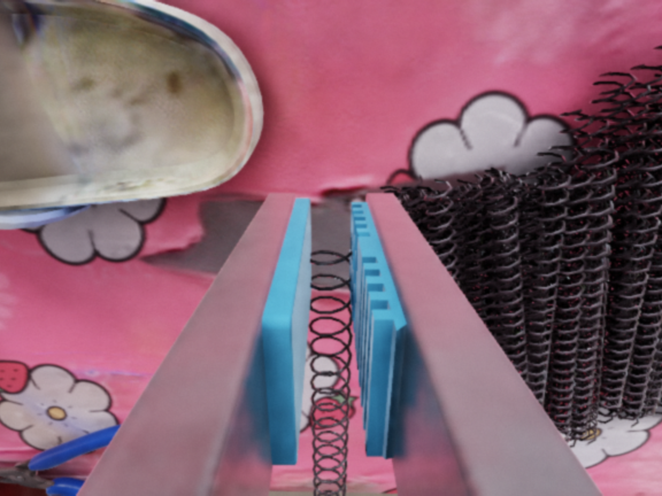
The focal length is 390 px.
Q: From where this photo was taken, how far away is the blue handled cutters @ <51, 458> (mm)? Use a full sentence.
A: The blue handled cutters @ <51, 458> lies at roughly 234mm from the camera.
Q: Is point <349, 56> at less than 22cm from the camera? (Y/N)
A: Y
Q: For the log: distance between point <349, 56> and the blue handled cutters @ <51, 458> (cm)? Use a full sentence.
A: distance from point <349, 56> to the blue handled cutters @ <51, 458> is roughly 28.2cm
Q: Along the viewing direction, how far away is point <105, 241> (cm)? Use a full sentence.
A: The z-distance from the camera to point <105, 241> is 17.2cm.
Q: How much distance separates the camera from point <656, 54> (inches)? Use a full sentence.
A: Seen from the camera, point <656, 54> lies at a depth of 5.5in.
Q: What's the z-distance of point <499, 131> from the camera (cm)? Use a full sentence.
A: In camera coordinates, point <499, 131> has a depth of 15.1cm.
